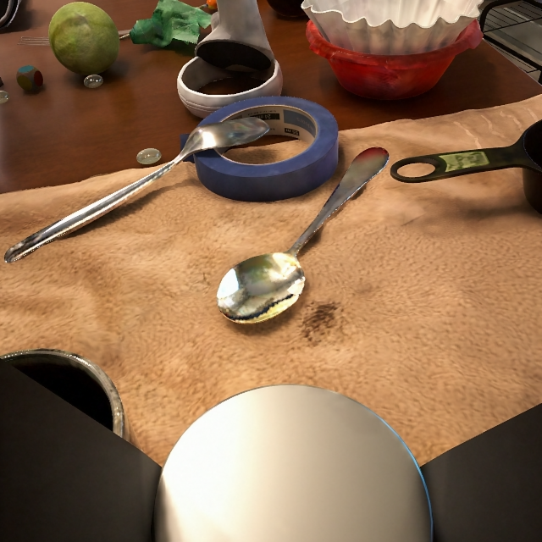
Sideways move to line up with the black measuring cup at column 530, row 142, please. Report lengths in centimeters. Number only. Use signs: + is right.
16.6
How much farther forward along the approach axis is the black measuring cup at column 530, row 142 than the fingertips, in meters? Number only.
0.287
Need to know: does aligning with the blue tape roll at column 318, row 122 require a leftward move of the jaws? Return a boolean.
False
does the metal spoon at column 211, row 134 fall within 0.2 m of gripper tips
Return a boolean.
False
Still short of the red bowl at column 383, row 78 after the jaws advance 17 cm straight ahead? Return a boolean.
True
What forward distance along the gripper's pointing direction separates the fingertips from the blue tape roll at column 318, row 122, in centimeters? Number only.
34.1
